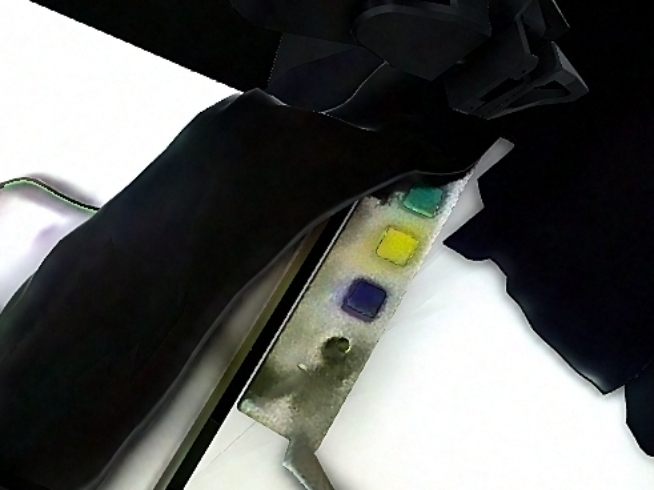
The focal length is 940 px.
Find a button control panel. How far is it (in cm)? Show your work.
Location: (276, 386)
Endpoints: (274, 431), (419, 173)
Size in pixels = √((419 − 274)² + (431 − 173)²) = 296 px
Physical size ≈ 23.2 cm
Depth = focal length × physical size / size in pixels = 940 × 23.2 / 296 = 73.7 cm
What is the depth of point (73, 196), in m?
0.832
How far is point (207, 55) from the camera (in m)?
1.899
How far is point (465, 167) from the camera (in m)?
0.753
